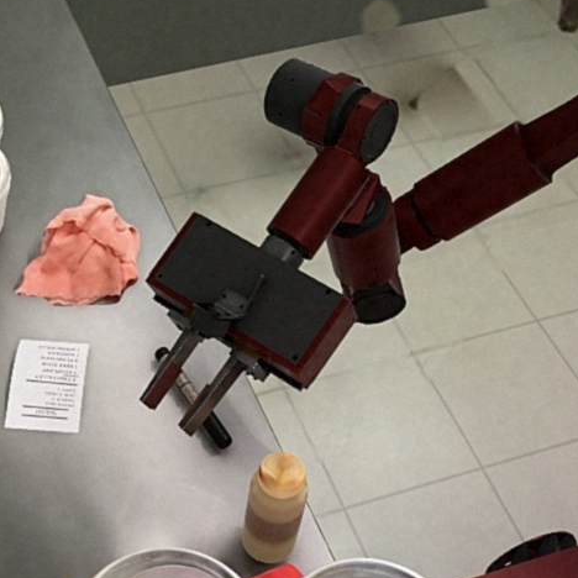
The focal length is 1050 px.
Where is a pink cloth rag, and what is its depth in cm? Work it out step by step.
Pixel: (103, 264)
Edges: (43, 236), (133, 284)
Span in the image = sqrt((133 - 43)**2 + (284 - 236)**2) = 102 px
True span ~ 12.0 cm
Distance from the camera = focal length * true span / span in the image = 1050 * 12.0 / 102 = 123.5 cm
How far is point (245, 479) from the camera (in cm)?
108.9
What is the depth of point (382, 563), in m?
0.78
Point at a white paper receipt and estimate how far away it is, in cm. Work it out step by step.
Pixel: (50, 389)
Edges: (11, 381), (82, 390)
Span in the image = sqrt((82 - 11)**2 + (390 - 381)**2) = 72 px
True span ~ 7.8 cm
Distance from the camera = focal length * true span / span in the image = 1050 * 7.8 / 72 = 113.8 cm
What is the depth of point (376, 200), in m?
1.01
